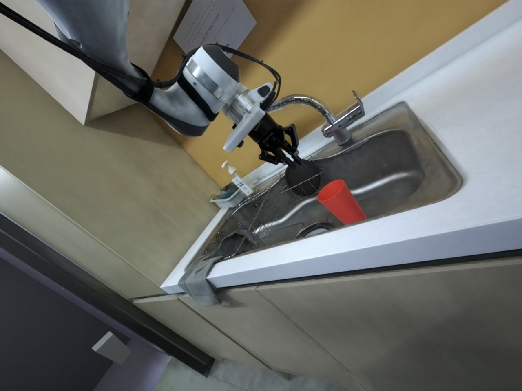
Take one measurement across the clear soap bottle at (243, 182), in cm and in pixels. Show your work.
True size ≈ 14.7 cm
Endpoints: (234, 172), (254, 194)
Apparent size = √((254 - 234)² + (194 - 172)²) = 30 px
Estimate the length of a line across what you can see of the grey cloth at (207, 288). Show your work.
True size ≈ 14.3 cm
Endpoints: (205, 260), (209, 306)
Apparent size = √((209 - 205)² + (306 - 260)²) = 46 px
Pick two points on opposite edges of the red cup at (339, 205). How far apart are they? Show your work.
True size ≈ 7.4 cm
Endpoints: (331, 211), (353, 197)
Apparent size = √((353 - 331)² + (211 - 197)²) = 26 px
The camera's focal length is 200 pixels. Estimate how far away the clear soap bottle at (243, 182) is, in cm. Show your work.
Depth = focal length × true size / apparent size = 200 × 14.7 / 30 = 98.0 cm
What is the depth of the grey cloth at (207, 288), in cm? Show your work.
Depth = focal length × true size / apparent size = 200 × 14.3 / 46 = 62.2 cm
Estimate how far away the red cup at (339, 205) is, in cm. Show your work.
Depth = focal length × true size / apparent size = 200 × 7.4 / 26 = 56.9 cm
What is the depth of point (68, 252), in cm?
101.9
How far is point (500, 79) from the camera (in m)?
0.369
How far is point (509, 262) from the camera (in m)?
0.238
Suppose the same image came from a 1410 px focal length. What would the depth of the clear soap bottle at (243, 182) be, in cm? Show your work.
Depth = focal length × true size / apparent size = 1410 × 14.7 / 30 = 690.9 cm
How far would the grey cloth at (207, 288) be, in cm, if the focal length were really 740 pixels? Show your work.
Depth = focal length × true size / apparent size = 740 × 14.3 / 46 = 230.0 cm
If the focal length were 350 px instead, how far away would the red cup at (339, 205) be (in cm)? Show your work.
Depth = focal length × true size / apparent size = 350 × 7.4 / 26 = 99.6 cm
